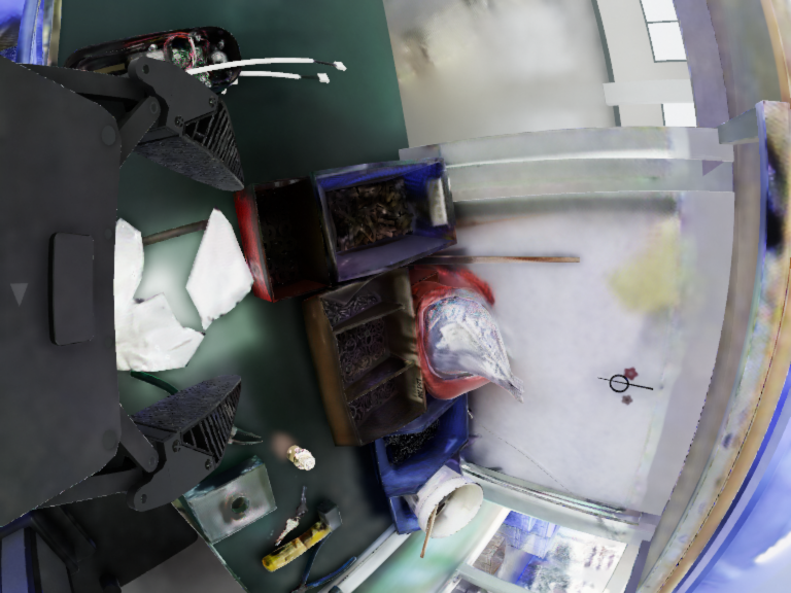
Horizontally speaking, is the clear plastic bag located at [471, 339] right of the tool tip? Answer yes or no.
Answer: yes
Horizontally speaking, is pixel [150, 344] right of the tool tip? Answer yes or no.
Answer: no
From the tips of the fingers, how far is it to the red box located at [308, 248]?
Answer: Approximately 24.1 cm.
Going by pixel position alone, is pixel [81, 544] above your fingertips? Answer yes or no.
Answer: No.
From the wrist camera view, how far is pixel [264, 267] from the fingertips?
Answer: Approximately 18.0 cm.
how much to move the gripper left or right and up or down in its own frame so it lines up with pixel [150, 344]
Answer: The in-plane displacement from the gripper axis to pixel [150, 344] amounts to 16.4 cm to the left and 5.9 cm down.
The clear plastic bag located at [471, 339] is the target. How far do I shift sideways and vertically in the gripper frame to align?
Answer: The gripper should go 16.3 cm to the right and 7.8 cm down.
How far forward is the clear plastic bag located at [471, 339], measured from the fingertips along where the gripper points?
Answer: About 31.5 cm, forward only.
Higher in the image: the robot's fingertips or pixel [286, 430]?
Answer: The robot's fingertips are higher in the image.
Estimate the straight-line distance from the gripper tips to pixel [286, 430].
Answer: About 32.6 cm straight-line.
